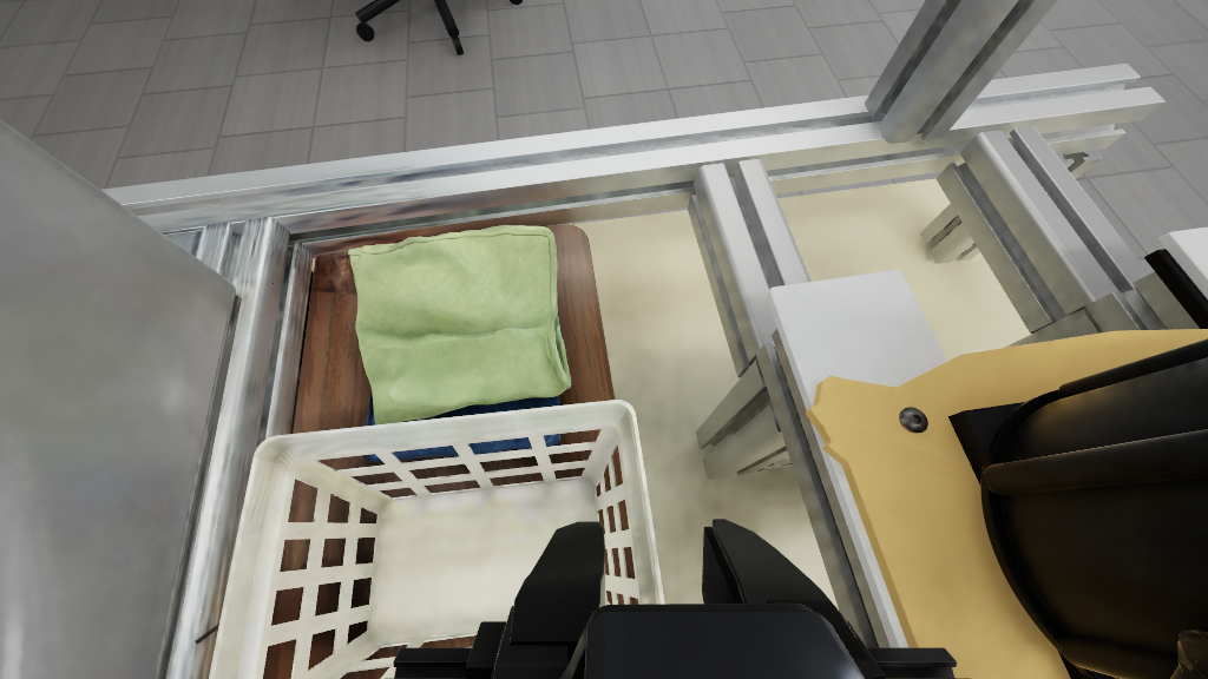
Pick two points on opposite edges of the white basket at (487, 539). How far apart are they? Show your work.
Physical size ~ 14.5 cm
Opposite edges: (230, 567), (652, 522)
Apparent size = sqrt((652 - 230)**2 + (567 - 522)**2) = 424 px
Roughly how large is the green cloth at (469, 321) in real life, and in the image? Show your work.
Physical size ~ 10.3 cm
Opposite edges: (357, 336), (557, 310)
Apparent size = sqrt((557 - 357)**2 + (336 - 310)**2) = 202 px
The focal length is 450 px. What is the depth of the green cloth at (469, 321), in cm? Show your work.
Distance = focal length * physical size / apparent size = 450 * 10.3 / 202 = 22.9 cm
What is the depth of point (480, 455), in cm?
18.9
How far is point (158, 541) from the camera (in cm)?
16.4
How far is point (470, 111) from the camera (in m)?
1.536
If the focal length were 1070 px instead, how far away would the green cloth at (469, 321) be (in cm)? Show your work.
Distance = focal length * physical size / apparent size = 1070 * 10.3 / 202 = 54.6 cm
